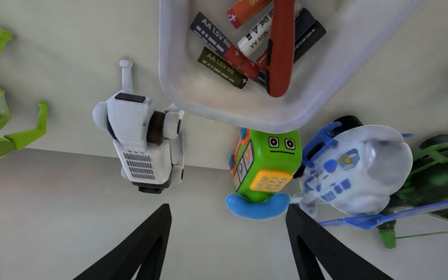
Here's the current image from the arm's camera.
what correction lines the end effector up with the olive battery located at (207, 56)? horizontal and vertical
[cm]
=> left 2 cm, up 8 cm
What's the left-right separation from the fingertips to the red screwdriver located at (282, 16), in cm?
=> right 3 cm
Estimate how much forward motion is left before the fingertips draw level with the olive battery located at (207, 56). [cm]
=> 9 cm
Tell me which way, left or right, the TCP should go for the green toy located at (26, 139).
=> left
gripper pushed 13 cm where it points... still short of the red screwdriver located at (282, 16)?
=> no
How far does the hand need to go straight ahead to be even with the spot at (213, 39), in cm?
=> 9 cm
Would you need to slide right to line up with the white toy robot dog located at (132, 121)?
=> no
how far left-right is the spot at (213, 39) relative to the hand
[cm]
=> left 1 cm
